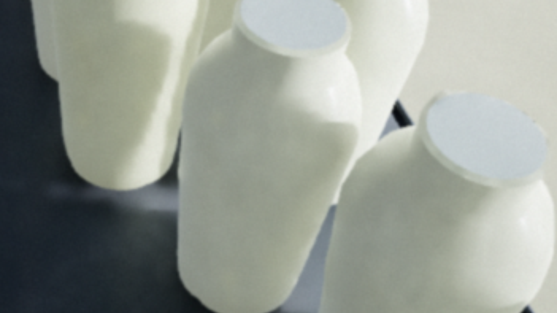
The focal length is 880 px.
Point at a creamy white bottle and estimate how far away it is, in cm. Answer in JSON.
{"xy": [303, 113], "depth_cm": 30.0}
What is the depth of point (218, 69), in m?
0.310
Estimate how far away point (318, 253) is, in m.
0.417
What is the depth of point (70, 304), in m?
0.382
